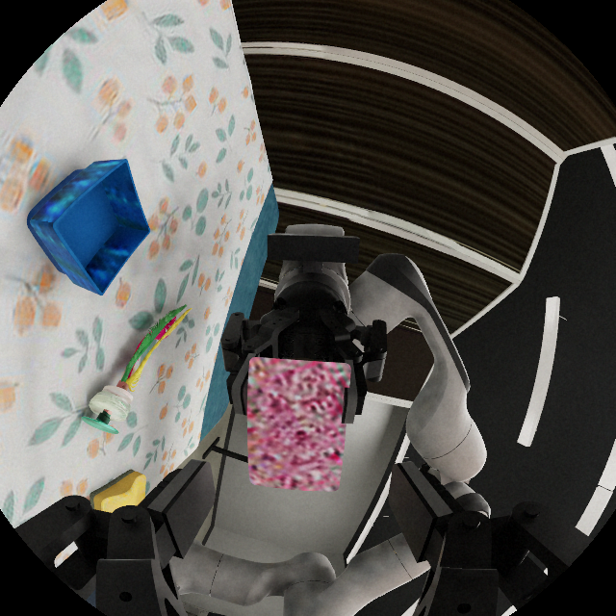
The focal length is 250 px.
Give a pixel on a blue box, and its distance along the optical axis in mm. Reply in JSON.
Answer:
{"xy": [87, 222], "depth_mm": 119}

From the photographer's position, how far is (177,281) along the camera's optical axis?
1.001 ft

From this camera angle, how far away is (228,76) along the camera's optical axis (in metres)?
0.222

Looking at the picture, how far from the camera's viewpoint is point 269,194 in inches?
23.70

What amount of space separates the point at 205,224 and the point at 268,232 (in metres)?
0.389

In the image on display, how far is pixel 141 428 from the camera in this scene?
0.881 feet

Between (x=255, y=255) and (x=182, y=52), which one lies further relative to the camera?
(x=255, y=255)

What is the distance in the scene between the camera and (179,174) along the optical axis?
0.232 m

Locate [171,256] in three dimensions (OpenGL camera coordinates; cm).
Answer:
(-16.6, 6.3, -27.5)

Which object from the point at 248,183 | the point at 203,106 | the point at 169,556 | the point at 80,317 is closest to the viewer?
the point at 169,556

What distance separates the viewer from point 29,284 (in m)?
0.093

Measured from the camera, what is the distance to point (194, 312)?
38.2 cm

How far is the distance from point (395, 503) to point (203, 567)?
0.488 m

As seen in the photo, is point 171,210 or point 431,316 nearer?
point 171,210

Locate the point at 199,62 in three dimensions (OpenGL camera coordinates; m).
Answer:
(-0.116, 0.263, -0.161)

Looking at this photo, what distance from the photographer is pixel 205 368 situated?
0.485 m

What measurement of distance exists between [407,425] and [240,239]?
47.3 cm

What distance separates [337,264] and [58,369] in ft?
0.949

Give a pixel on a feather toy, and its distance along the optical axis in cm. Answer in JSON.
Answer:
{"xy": [108, 402], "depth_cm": 16.6}
